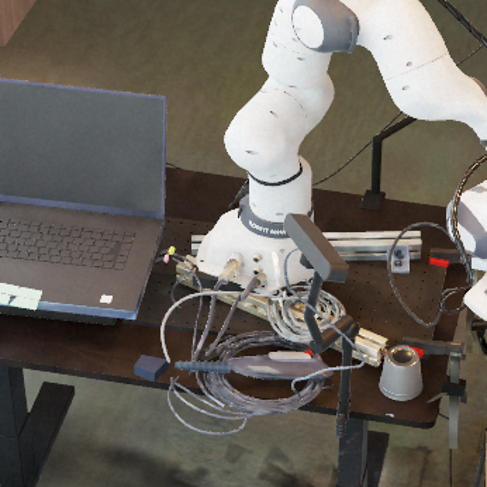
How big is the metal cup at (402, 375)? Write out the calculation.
Real size ≈ 9.5 cm
Endpoints: (397, 399), (409, 347)
Size in pixels = √((409 − 397)² + (399 − 347)²) = 53 px
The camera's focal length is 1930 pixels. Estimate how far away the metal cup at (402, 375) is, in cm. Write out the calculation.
Depth = focal length × real size / size in pixels = 1930 × 9.5 / 53 = 345.9 cm
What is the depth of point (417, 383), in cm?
338.9
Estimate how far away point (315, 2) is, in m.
2.977
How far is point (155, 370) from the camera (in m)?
3.380
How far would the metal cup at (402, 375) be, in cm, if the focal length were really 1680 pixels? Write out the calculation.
Depth = focal length × real size / size in pixels = 1680 × 9.5 / 53 = 301.1 cm
